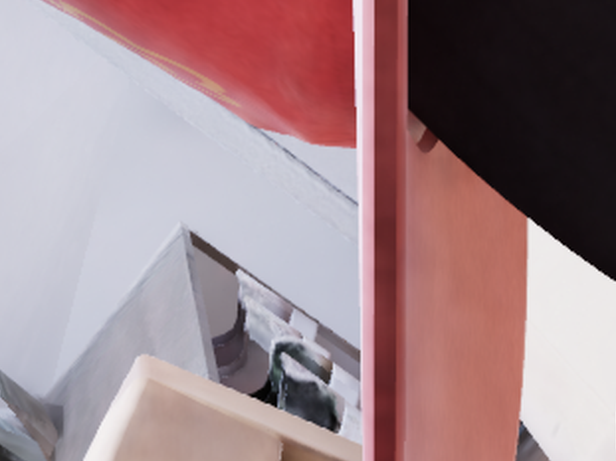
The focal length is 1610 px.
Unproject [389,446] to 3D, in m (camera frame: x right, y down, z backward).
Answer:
(0.006, 0.015, -0.110)

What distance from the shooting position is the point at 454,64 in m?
0.19

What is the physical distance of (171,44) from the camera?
182mm

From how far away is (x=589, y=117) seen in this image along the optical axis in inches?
7.46

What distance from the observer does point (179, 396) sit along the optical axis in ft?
1.75

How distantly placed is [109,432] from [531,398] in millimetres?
135

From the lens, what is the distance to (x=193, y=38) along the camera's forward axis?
7.00 inches

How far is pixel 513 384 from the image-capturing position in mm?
260

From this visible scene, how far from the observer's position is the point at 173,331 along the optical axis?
73.64 inches

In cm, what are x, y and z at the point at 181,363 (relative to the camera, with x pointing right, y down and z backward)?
(-13.5, 14.2, -174.0)

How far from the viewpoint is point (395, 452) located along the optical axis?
0.11 meters

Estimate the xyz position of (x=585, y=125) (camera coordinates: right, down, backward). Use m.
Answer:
(0.033, -0.012, -0.190)

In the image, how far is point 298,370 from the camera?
167.3 centimetres

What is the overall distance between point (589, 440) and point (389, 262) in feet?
1.23
